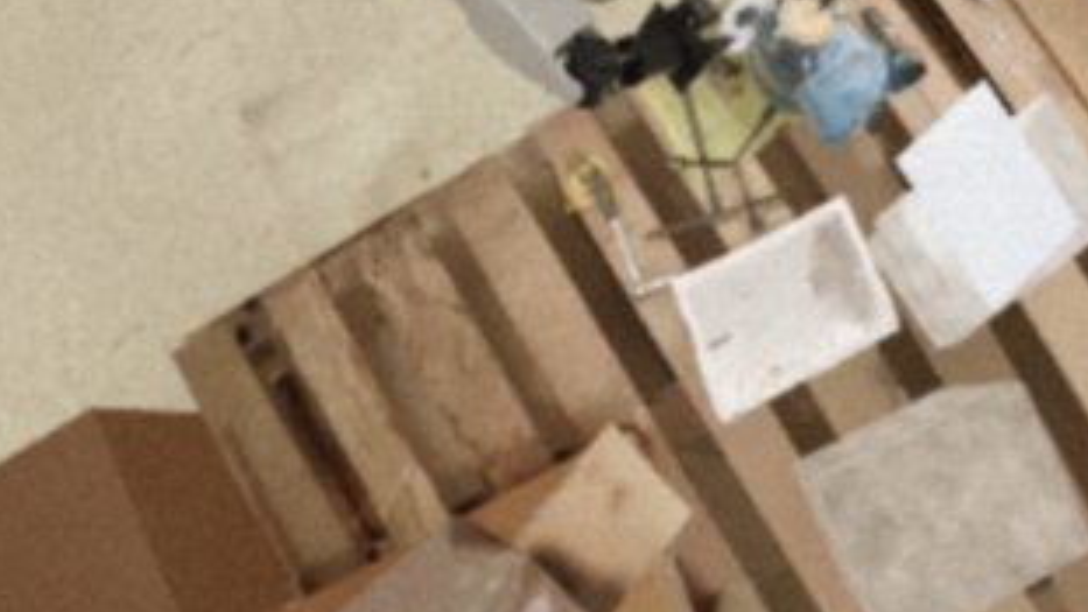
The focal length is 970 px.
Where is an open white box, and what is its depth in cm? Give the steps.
Location: (743, 333)
Edge pixels: (696, 353), (874, 262)
Size in the image = sqrt((874 - 696)^2 + (353 - 262)^2) = 200 px
Physical size ≈ 24.0 cm
Depth = focal length * physical size / size in the image = 970 * 24.0 / 200 = 116.4 cm
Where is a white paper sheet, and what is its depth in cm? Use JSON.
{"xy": [1005, 222], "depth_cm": 97.2}
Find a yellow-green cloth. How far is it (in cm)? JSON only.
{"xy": [736, 117], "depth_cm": 131.3}
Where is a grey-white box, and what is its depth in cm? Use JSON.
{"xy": [1079, 183], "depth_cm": 96.7}
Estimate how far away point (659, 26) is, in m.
1.175
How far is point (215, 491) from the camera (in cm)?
129.7
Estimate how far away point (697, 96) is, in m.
1.329
